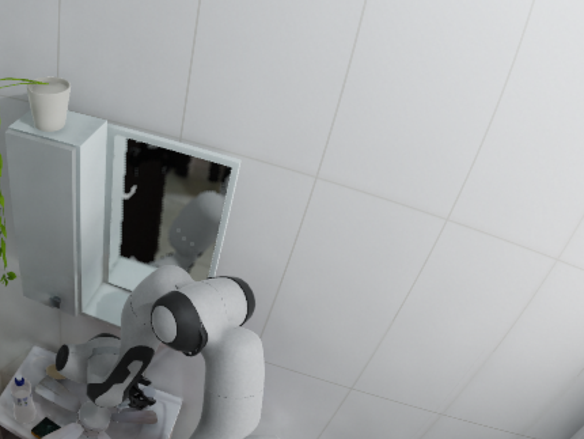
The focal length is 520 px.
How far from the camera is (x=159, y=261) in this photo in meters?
1.147

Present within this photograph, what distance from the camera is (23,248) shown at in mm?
1025

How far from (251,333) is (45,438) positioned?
2.373 feet

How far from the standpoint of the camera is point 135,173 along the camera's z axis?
1016 mm

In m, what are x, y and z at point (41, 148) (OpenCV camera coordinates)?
(-0.454, -0.134, 0.861)

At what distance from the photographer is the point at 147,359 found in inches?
40.22

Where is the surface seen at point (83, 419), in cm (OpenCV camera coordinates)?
(-54.3, 55.0, 124.7)

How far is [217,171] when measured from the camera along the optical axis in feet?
3.228

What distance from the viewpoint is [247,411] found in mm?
879

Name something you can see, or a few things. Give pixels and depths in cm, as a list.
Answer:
- wall cabinet door [41,203]: 93.9 cm
- mirror cabinet [163,201]: 104.6 cm
- ceiling fan [97,420]: 125.8 cm
- hanging plant [45,105]: 83.1 cm

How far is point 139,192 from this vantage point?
1042 millimetres

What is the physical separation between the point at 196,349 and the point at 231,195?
314 mm

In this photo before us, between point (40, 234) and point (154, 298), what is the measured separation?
0.964ft

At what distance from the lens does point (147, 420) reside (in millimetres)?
1361
